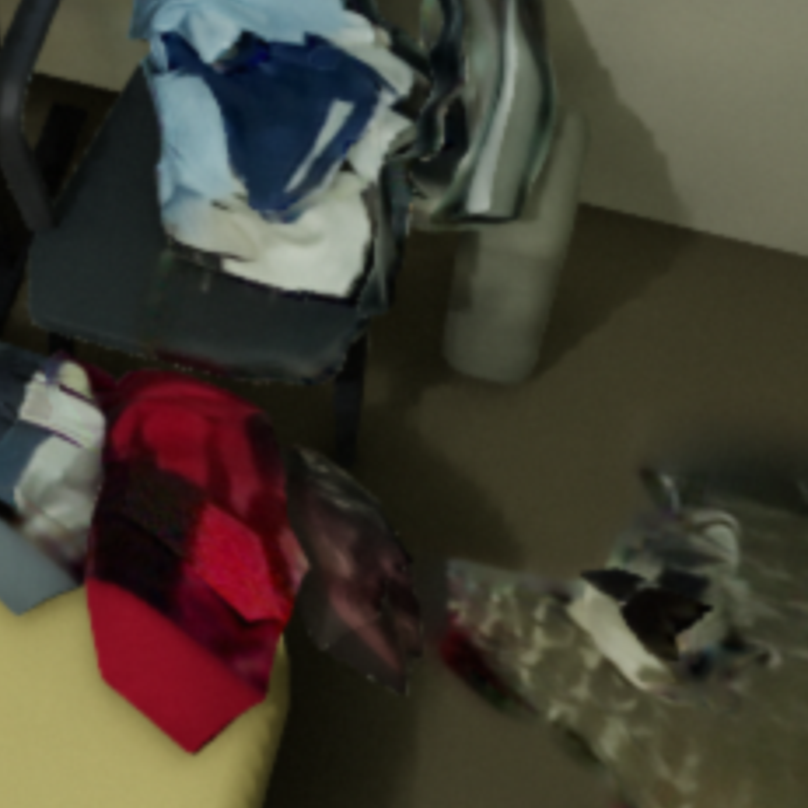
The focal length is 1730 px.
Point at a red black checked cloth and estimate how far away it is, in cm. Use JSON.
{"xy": [194, 477], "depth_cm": 193.1}
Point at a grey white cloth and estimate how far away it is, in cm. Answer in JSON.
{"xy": [8, 508], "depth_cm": 191.2}
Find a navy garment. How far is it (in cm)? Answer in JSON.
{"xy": [271, 89], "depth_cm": 214.7}
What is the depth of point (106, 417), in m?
2.012
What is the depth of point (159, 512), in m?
1.898
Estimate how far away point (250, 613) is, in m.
1.880
